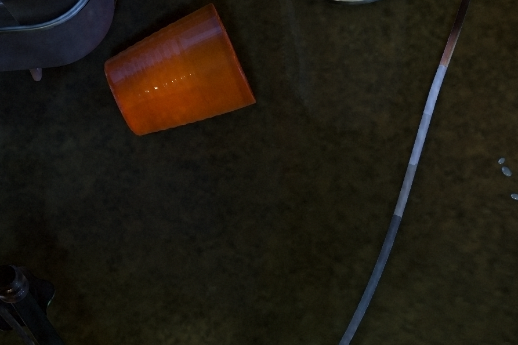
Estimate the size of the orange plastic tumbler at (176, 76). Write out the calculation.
Real size ≈ 8.9 cm
Opposite edges: (116, 103), (235, 52)
Size in the image = √((235 − 116)² + (103 − 52)²) = 129 px
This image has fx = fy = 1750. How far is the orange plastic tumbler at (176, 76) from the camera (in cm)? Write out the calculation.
Depth = focal length × real size / size in the image = 1750 × 8.9 / 129 = 120.7 cm
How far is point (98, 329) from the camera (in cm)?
120.0
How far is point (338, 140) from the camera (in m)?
1.241
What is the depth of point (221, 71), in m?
1.186
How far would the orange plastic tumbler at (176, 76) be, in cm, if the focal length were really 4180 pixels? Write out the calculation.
Depth = focal length × real size / size in the image = 4180 × 8.9 / 129 = 288.4 cm
